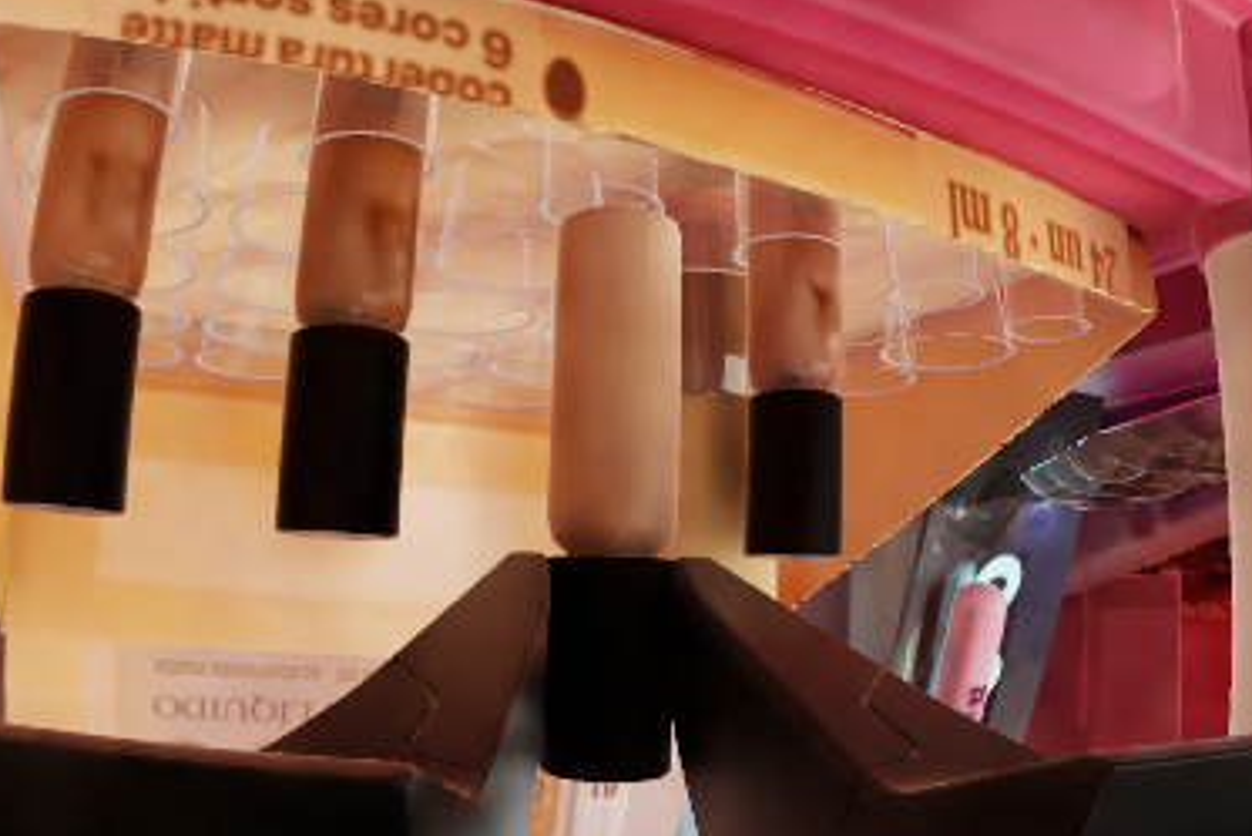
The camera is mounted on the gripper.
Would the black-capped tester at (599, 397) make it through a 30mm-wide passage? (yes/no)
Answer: yes
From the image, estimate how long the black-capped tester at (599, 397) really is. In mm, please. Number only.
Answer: 38
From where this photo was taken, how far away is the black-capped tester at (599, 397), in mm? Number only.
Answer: 103
